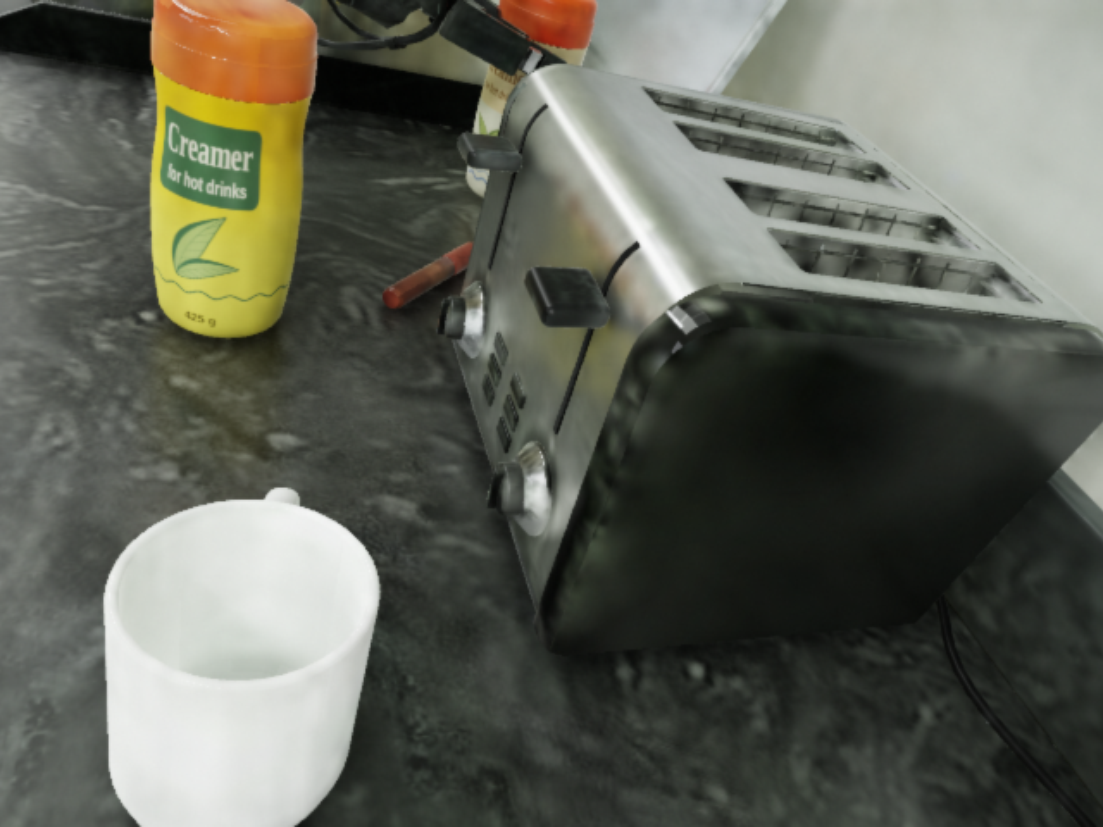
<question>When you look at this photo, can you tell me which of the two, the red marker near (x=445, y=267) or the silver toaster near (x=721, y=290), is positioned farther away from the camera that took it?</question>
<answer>red marker</answer>
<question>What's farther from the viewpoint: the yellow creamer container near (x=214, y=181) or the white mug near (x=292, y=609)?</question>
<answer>yellow creamer container</answer>
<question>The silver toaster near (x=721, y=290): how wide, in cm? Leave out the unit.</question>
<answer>31.2</answer>
